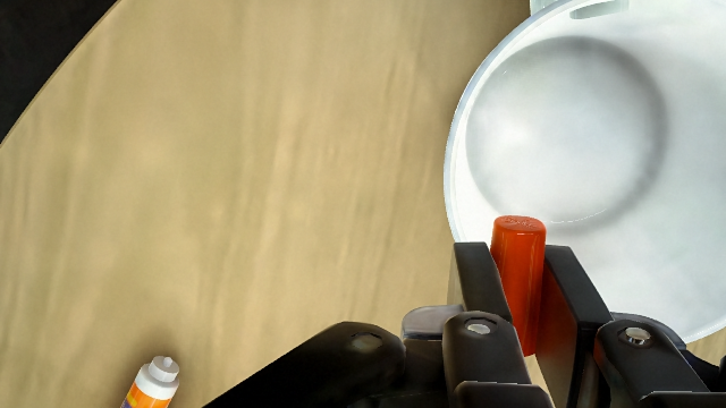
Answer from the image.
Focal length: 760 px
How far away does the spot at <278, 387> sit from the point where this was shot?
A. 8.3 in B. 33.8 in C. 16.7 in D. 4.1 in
D.
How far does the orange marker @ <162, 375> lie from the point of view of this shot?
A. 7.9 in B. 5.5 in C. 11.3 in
C.
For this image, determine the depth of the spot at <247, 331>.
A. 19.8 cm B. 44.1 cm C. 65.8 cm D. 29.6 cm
D.
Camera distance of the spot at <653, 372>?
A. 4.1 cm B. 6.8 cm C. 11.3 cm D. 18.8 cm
C.
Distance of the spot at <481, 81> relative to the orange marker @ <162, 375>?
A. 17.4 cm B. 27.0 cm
A.
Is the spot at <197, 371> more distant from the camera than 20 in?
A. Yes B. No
B.
